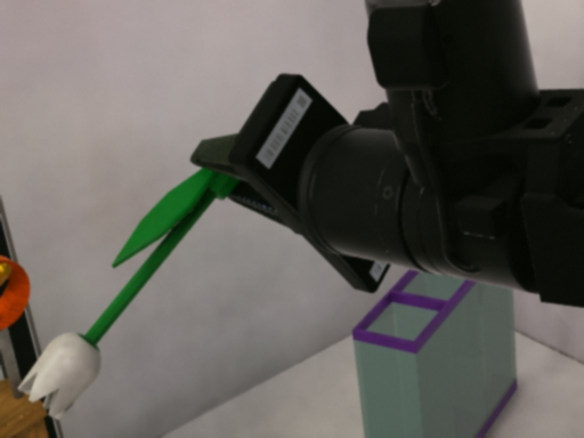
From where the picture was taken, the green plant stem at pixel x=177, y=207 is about 58.4 centimetres away.
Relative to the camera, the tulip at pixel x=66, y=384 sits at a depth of 56.7 centimetres.
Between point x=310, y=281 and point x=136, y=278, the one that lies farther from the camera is point x=310, y=281.
